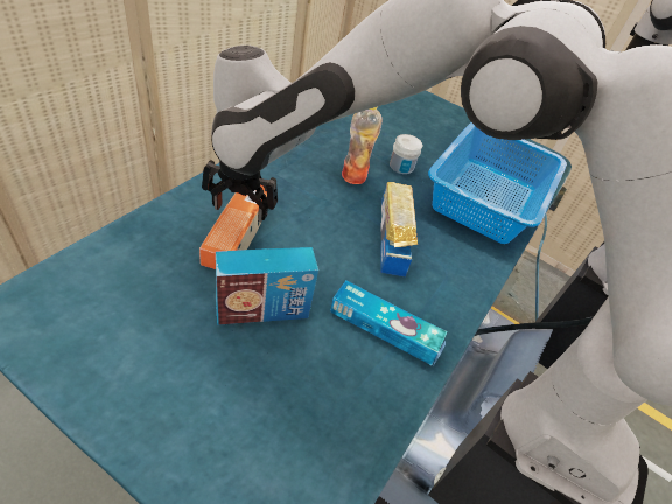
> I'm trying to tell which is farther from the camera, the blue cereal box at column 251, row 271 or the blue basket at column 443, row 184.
Probably the blue basket.
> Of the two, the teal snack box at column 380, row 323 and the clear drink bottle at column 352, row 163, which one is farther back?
I'd go with the clear drink bottle.
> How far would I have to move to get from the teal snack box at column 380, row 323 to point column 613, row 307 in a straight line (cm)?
They're about 40.2 cm apart.
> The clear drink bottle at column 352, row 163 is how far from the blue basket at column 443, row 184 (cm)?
Around 22.4 cm, point to point.
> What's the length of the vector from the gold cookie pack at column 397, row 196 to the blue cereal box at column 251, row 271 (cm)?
Close to 40.7 cm.
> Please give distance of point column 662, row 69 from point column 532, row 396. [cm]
Best guess: 49.5 cm.
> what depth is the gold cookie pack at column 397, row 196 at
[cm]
Approximately 102.5 cm.
